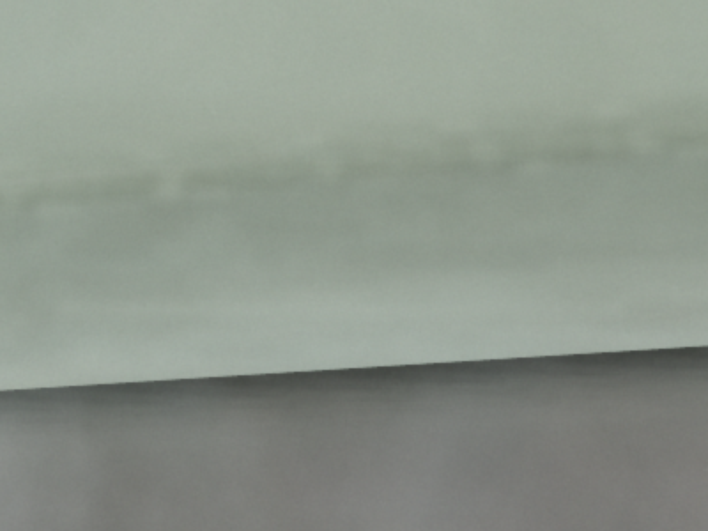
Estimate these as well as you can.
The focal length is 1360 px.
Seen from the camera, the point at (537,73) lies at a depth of 0.093 metres.
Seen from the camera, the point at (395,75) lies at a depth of 0.094 metres.
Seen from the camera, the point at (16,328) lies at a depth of 0.119 metres.
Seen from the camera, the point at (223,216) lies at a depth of 0.100 metres.
